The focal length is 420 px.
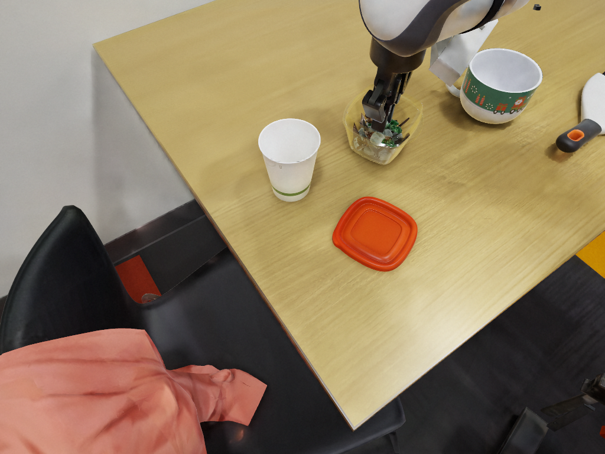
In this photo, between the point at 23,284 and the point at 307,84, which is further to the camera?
the point at 307,84

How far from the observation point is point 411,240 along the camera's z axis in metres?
0.613

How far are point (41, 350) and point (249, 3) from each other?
0.850 metres

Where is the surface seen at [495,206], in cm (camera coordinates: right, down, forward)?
(30.6, -3.2, 65.8)

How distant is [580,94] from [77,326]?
961mm

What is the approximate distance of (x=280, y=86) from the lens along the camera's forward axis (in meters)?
0.814

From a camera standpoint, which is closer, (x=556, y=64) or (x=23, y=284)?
(x=23, y=284)

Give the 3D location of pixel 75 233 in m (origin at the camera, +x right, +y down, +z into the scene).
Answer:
(-0.328, 0.009, 0.601)

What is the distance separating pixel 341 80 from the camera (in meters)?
0.822

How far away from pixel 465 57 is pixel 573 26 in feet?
2.091

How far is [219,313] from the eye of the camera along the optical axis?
2.776ft

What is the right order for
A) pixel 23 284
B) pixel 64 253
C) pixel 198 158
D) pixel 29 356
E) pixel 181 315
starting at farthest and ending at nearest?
pixel 181 315 > pixel 198 158 > pixel 64 253 > pixel 23 284 > pixel 29 356

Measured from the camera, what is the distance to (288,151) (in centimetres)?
65.7

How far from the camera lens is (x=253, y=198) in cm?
66.7

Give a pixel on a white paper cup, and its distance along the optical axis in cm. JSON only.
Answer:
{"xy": [291, 144], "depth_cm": 64.7}

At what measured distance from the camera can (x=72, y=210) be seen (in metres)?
0.598

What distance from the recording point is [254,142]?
733mm

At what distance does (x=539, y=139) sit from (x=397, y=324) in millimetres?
446
